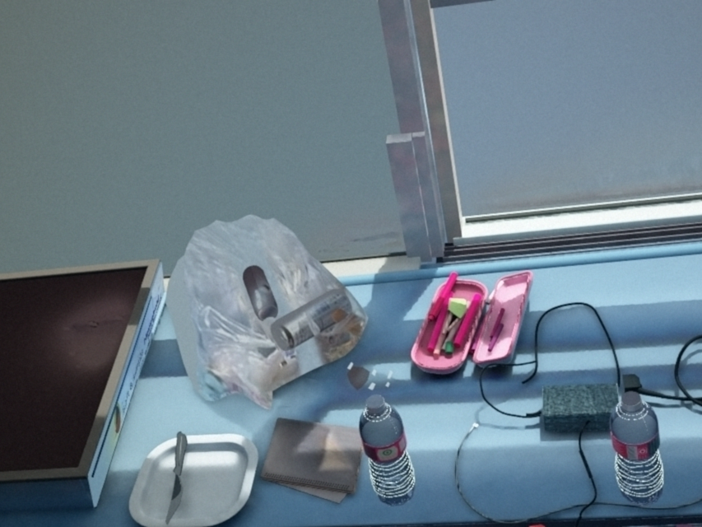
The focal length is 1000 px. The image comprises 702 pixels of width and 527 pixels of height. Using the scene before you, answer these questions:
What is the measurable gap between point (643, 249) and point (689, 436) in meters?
0.47

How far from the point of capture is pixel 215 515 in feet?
5.14

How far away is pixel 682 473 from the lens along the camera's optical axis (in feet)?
4.82

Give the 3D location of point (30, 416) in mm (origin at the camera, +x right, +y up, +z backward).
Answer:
(-552, -263, -1720)

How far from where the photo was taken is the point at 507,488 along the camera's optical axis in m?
1.51

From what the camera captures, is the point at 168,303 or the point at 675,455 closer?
the point at 675,455

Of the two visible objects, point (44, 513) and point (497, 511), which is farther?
point (44, 513)

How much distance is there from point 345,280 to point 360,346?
193 millimetres

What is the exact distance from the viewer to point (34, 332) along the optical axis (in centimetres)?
190.4

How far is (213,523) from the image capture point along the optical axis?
1.53 metres

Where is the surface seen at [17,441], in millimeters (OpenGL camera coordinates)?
(-558, -299, -1676)

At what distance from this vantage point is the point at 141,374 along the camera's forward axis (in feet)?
6.17

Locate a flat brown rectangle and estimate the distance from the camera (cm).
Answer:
(335, 451), 162.2 cm

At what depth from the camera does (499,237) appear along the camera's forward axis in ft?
6.58

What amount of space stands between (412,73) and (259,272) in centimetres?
45.8

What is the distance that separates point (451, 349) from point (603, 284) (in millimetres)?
325

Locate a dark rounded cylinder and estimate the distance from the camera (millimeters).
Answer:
(260, 287), 1814 millimeters

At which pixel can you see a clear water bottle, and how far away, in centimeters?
(396, 490), 148.9 centimeters

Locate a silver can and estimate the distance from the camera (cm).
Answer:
(321, 310), 176.3 cm

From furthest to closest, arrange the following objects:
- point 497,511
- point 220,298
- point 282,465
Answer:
1. point 220,298
2. point 282,465
3. point 497,511

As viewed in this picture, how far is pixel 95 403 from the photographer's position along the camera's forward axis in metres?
1.71
